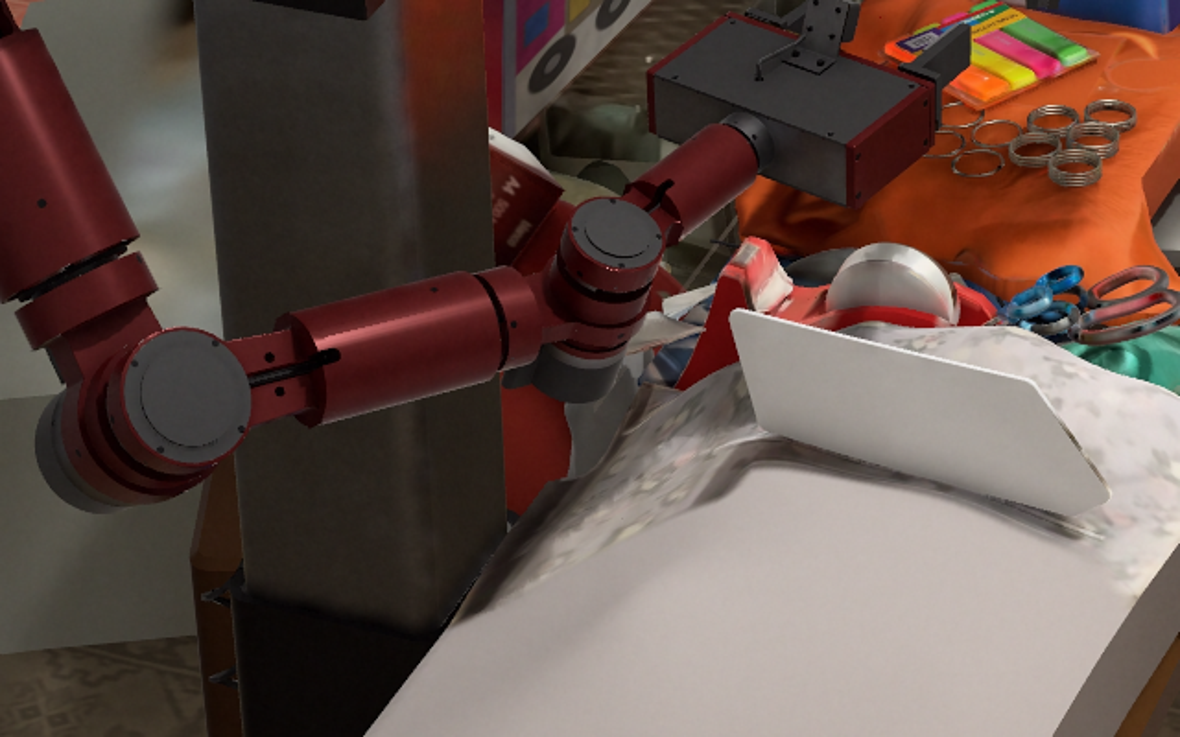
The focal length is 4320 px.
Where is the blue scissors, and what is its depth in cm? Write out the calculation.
Location: (1018, 304)
Edge pixels: (1005, 320), (1080, 266)
Span in the image = √((1080 − 1005)² + (320 − 266)²) = 92 px
Actual span ≈ 5.9 cm
Depth = focal length × actual span ÷ span in the image = 4320 × 5.9 ÷ 92 = 277.0 cm
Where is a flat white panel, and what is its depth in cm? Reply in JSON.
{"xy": [799, 371], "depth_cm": 253.9}
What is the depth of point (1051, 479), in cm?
247.6
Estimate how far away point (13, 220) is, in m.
2.34
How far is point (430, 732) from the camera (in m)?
2.45
